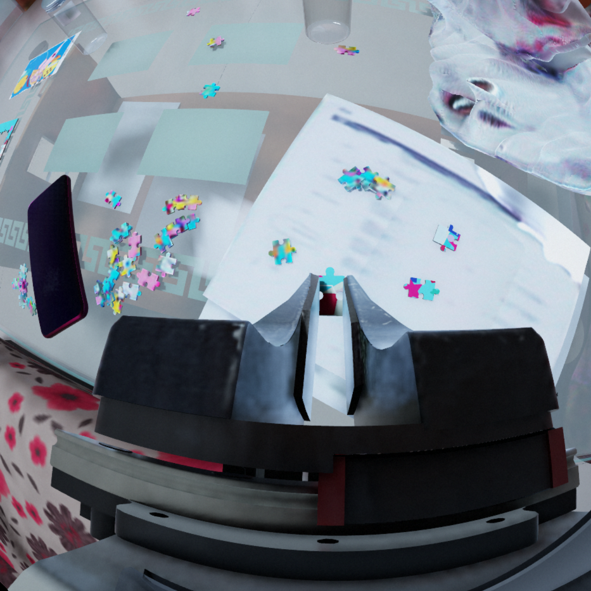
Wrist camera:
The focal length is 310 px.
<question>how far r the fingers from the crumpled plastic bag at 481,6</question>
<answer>0.303 metres</answer>
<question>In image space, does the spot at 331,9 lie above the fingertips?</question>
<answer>yes</answer>
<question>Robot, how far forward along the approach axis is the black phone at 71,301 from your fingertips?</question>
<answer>0.019 metres</answer>
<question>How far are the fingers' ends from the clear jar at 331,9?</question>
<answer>0.260 metres</answer>
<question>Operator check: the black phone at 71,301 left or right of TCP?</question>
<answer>left</answer>
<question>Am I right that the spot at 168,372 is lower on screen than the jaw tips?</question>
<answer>yes</answer>
